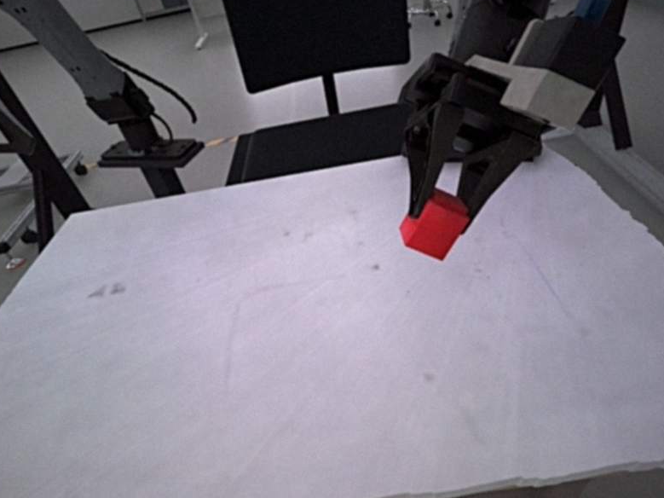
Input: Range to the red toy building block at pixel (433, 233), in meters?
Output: 0.287
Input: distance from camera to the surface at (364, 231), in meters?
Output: 0.535
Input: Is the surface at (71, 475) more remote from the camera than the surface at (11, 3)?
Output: Nope.
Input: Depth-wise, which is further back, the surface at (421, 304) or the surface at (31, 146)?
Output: surface at (421, 304)
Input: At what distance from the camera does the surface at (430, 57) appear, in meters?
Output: 0.263
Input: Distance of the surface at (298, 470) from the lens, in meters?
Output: 0.322
